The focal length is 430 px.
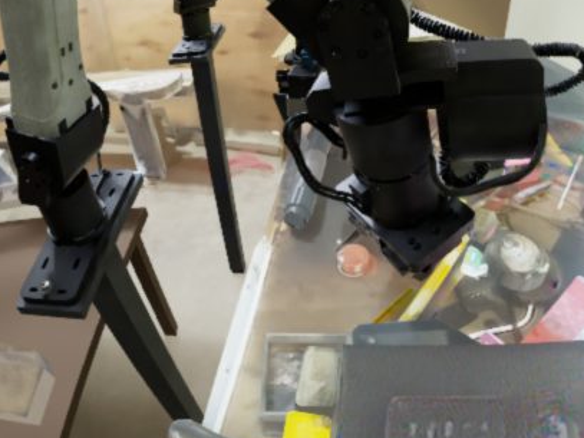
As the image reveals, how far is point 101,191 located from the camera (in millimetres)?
474

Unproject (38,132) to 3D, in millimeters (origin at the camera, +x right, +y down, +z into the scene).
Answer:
(-207, -73, 308)

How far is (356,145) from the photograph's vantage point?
256 mm

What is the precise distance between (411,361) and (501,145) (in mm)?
131

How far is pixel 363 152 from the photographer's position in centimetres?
25.7

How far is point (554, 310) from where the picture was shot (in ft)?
1.074

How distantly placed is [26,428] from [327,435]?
25.37 inches

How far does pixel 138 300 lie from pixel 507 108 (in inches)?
19.17

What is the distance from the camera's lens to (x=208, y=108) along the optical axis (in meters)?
0.974

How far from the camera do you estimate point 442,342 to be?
31.8 centimetres

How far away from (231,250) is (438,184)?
107.9 cm

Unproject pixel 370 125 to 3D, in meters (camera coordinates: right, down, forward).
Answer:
(0.044, -0.052, 0.235)

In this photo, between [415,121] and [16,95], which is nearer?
[415,121]

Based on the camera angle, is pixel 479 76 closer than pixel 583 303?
Yes

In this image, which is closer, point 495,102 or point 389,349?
point 389,349

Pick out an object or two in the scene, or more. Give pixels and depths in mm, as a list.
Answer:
- grey cylinder (304, 201): 438 mm
- yellow stick (428, 289): 363 mm

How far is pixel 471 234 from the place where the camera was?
0.413m

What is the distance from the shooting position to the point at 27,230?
0.912 metres
